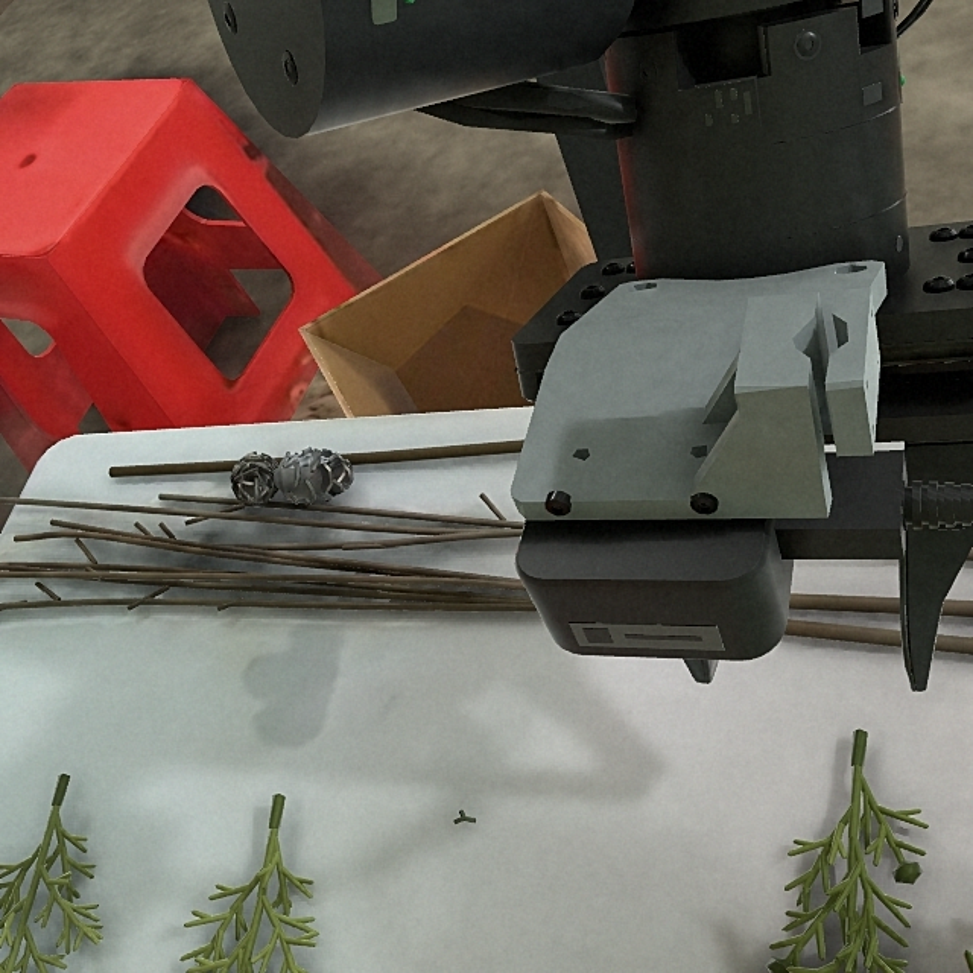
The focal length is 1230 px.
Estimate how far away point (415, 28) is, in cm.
18.9
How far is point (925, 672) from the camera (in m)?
0.28
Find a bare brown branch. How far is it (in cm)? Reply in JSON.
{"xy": [482, 581], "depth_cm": 42.1}
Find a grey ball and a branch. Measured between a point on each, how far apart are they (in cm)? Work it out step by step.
Grey ball: pixel (312, 473), depth: about 46.8 cm
Branch: pixel (411, 456), depth: about 47.4 cm
Offset across the image: about 3.8 cm
Depth offset = 47.4 - 46.8 = 0.6 cm
Total distance = sqrt(offset across the image^2 + depth offset^2) = sqrt(3.8^2 + 0.6^2) = 3.8 cm
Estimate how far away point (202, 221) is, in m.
1.67
